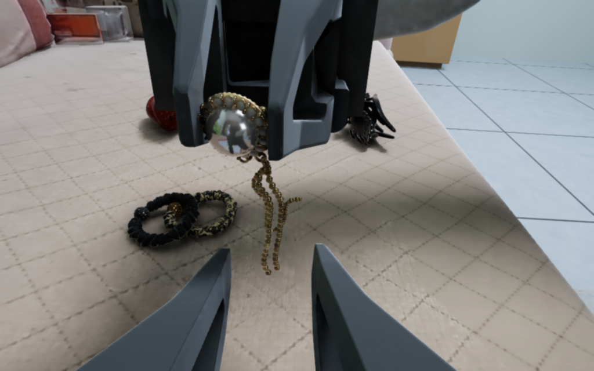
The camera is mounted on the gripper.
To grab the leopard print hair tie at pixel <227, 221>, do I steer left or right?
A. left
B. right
A. left
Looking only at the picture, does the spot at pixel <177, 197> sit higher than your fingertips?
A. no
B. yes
B. yes
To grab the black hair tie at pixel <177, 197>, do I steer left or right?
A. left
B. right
A. left
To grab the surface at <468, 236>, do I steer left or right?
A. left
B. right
B. right
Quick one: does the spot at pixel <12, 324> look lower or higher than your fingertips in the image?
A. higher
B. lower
B. lower
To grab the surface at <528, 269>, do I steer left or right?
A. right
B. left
A. right
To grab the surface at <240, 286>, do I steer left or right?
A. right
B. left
B. left
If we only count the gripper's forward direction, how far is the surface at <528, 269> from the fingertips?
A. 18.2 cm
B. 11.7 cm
B. 11.7 cm
